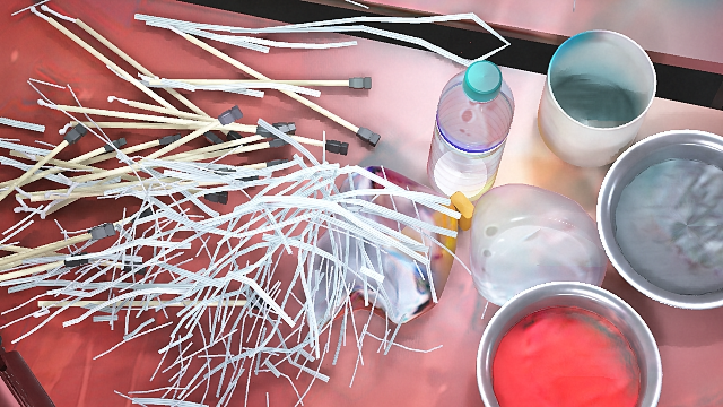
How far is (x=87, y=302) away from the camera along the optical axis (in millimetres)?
1842

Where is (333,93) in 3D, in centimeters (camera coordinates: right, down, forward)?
(-2.6, -10.5, 195.4)

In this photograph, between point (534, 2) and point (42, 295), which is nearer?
point (42, 295)

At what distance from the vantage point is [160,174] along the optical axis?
1.878 metres

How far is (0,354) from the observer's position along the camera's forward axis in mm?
1458

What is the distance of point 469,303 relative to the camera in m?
1.888

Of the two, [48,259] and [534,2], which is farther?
[534,2]

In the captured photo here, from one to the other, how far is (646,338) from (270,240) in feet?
1.135

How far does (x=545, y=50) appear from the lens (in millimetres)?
2687

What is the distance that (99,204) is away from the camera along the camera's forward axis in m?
1.908

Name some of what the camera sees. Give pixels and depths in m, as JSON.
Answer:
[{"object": "clear plastic bottle", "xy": [453, 164], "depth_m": 1.827}, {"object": "white cup", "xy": [598, 96], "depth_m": 1.958}]

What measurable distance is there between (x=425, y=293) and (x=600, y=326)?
16.2 centimetres

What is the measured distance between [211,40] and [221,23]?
0.066 ft

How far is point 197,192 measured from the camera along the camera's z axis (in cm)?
188.4

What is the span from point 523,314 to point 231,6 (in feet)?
3.164

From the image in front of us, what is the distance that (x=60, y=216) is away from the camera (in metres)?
1.903

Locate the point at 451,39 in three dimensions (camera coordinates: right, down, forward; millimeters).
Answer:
(117, -215, 2688)

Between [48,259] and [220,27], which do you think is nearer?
[48,259]
